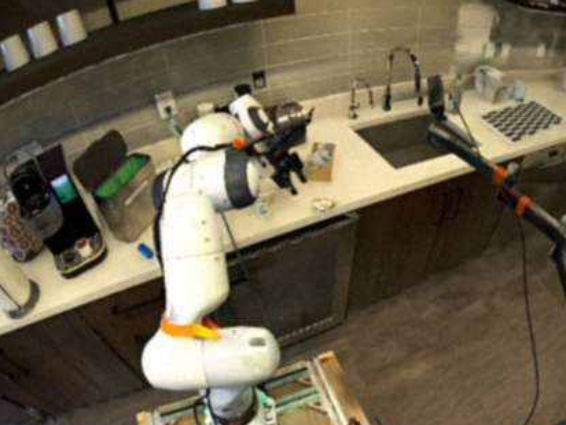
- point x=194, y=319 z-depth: 0.58 m
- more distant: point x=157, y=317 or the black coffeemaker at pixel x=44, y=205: point x=157, y=317
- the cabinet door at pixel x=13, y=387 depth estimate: 1.21 m
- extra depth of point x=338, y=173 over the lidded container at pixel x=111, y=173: 0.23 m
